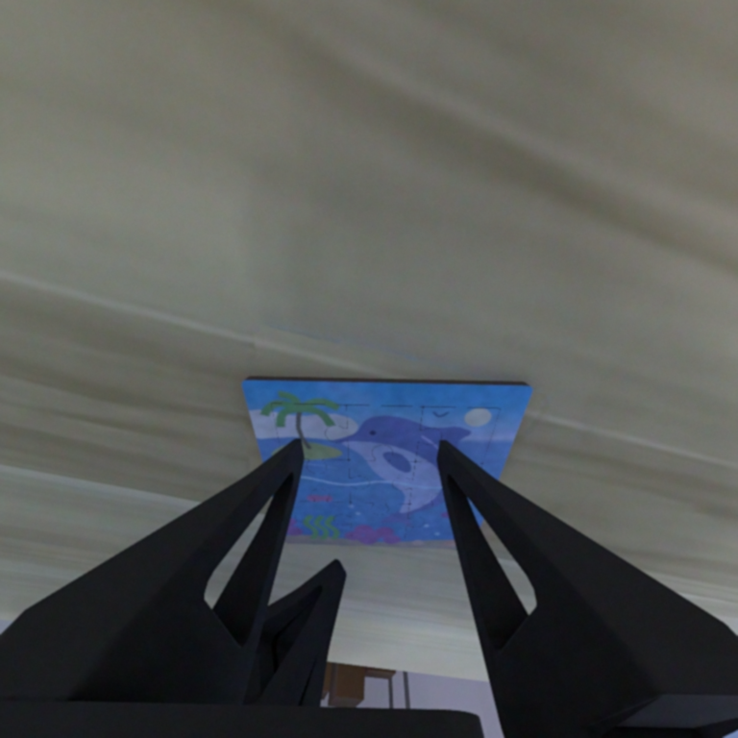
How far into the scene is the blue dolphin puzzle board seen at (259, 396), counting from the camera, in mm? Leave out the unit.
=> 113
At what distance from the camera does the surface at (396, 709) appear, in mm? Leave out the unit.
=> 26
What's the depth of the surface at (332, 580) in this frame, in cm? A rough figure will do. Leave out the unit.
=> 14
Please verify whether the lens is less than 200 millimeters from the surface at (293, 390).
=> yes
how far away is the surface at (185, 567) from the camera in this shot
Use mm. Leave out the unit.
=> 43
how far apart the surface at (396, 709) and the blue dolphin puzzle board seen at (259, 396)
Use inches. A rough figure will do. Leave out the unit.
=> 4
